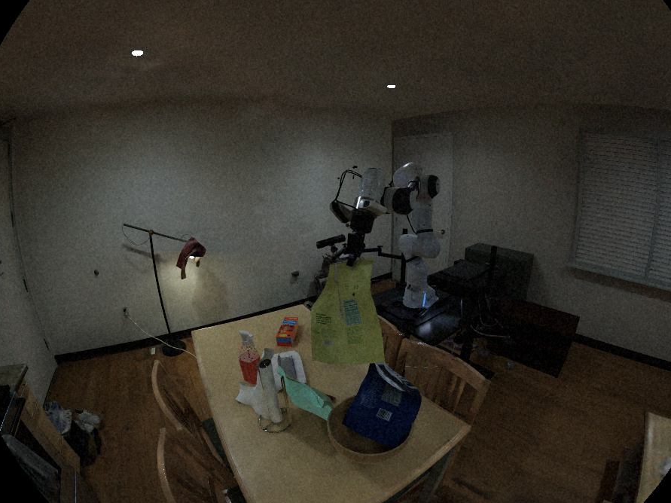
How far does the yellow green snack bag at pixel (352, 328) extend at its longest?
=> 329 millimetres
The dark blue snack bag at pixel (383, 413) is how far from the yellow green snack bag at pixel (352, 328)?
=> 294 millimetres
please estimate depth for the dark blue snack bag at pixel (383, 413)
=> 719 millimetres
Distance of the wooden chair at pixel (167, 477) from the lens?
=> 423 millimetres
